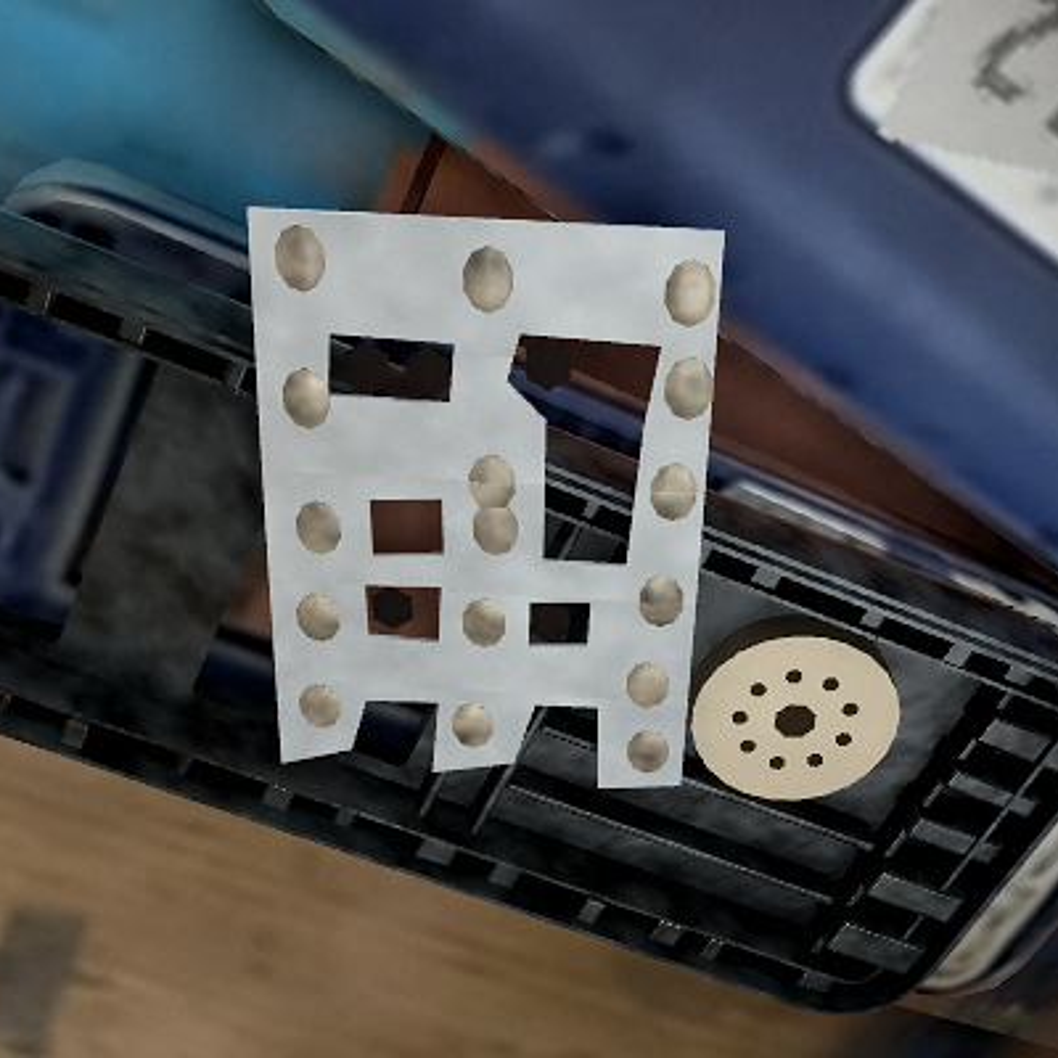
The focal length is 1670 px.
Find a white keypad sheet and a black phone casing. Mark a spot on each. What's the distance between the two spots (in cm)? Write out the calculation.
White keypad sheet: at (644, 678), depth ≈ 13.2 cm
Black phone casing: at (831, 850), depth ≈ 15.0 cm
Gap in the image plane ≈ 2.6 cm
Depth gap = 15.0 − 13.2 = 1.8 cm
Total distance = √(gap in the image plane² + depth gap²) = √(2.6² + 1.8²) = 3.2 cm
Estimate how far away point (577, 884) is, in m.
0.147
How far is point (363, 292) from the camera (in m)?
0.114
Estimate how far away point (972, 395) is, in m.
0.130
